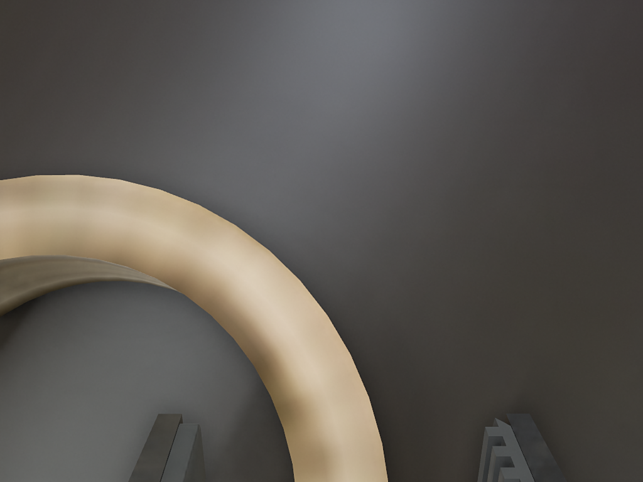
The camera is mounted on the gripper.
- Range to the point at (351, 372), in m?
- Around 0.086 metres.
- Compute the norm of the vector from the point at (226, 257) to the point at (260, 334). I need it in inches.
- Looks like 0.5 inches.
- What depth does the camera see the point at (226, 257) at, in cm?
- About 9.0 centimetres from the camera.
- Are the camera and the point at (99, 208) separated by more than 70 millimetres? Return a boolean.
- true
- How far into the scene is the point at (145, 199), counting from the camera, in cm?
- Estimated at 9.2 centimetres.
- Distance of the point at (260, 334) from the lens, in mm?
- Roughly 87 millimetres from the viewpoint.
